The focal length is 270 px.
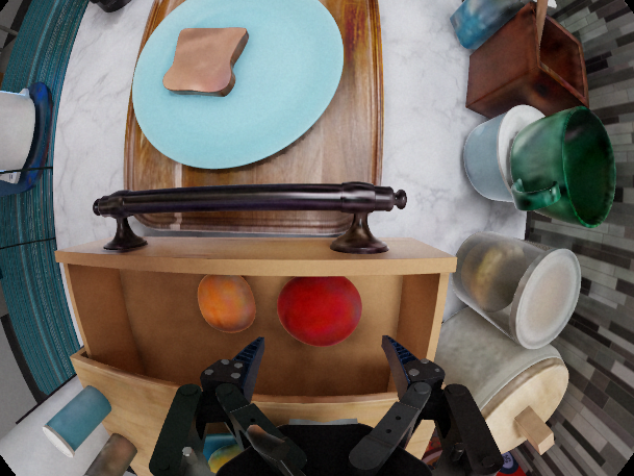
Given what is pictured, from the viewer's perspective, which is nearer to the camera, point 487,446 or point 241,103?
point 487,446

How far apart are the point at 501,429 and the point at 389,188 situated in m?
0.28

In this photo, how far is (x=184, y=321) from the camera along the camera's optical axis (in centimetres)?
29.2

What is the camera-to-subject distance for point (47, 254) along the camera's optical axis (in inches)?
12.38

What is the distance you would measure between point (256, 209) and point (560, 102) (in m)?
0.32

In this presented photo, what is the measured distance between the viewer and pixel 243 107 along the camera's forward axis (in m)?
0.26

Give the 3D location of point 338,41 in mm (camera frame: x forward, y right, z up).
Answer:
(229, 23, 210)

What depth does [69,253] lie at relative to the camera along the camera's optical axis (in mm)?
177

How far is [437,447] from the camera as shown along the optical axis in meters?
0.30

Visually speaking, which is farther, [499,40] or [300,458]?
[499,40]

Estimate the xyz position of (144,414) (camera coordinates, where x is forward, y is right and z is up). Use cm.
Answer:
(19.6, -18.2, -18.7)

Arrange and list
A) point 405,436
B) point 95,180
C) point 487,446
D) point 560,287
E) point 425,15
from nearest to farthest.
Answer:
point 487,446 → point 405,436 → point 560,287 → point 425,15 → point 95,180

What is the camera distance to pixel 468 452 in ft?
0.23

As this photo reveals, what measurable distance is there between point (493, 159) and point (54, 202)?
0.63 m

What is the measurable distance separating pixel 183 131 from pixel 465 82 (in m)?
0.36

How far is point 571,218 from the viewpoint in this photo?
0.15 metres

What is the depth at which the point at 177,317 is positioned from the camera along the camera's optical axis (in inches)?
11.44
